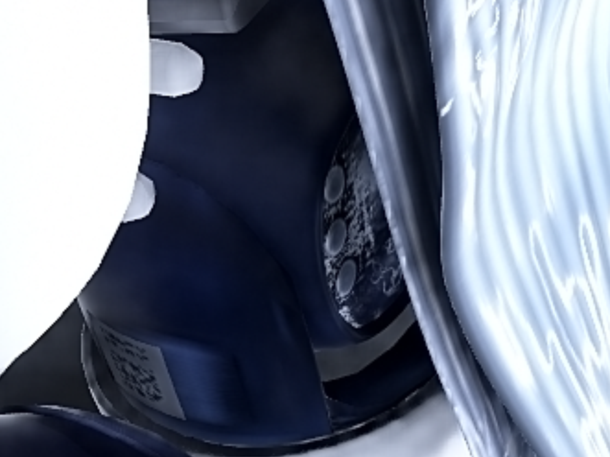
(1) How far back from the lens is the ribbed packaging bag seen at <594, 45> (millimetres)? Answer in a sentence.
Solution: It's roughly 279 millimetres from the lens.
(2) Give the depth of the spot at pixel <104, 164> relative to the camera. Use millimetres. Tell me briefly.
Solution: About 207 millimetres.
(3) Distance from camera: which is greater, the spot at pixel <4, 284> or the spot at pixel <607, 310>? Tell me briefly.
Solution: The spot at pixel <607, 310>.
